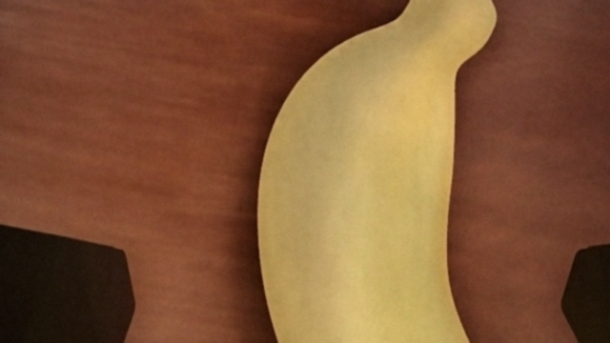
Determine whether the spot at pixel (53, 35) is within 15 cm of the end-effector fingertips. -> yes
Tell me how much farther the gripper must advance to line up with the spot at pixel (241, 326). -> Approximately 1.5 cm.
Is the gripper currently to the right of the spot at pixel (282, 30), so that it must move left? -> yes
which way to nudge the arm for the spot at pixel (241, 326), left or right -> The spot at pixel (241, 326)? left.
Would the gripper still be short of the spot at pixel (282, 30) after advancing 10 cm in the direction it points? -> no
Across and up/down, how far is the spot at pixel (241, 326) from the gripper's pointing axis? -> Shift 1.9 cm left and 2.6 cm down.
